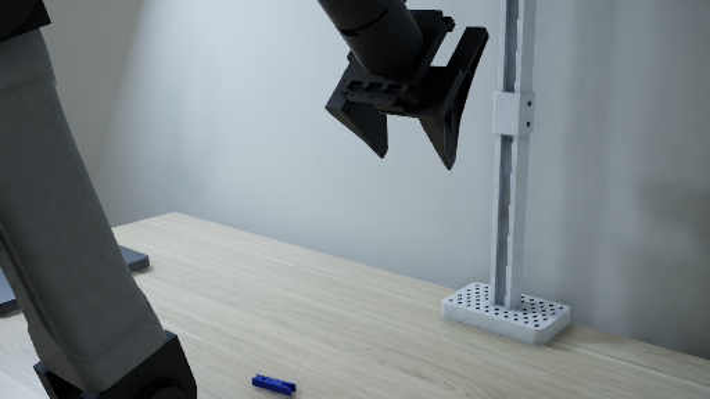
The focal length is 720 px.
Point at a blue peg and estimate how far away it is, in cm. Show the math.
Position in the image: (284, 389)
Edge pixels: (252, 379), (295, 390)
Span in pixels = sqrt((295 - 252)**2 + (390 - 379)**2) = 44 px
True span ~ 4.3 cm
Depth = focal length * true span / span in pixels = 720 * 4.3 / 44 = 70.4 cm
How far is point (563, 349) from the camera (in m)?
0.762
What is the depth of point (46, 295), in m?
0.381
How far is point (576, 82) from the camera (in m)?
0.798
